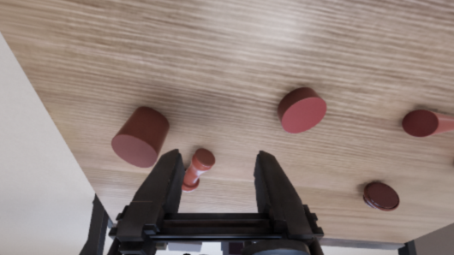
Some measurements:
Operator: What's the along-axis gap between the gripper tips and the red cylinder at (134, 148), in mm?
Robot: 15 mm
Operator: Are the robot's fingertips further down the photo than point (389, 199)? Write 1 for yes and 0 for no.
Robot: 0
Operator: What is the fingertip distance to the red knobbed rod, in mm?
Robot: 57 mm
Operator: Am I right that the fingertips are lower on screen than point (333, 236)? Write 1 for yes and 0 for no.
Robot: 0
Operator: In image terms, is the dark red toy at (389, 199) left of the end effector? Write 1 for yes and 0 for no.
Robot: 0
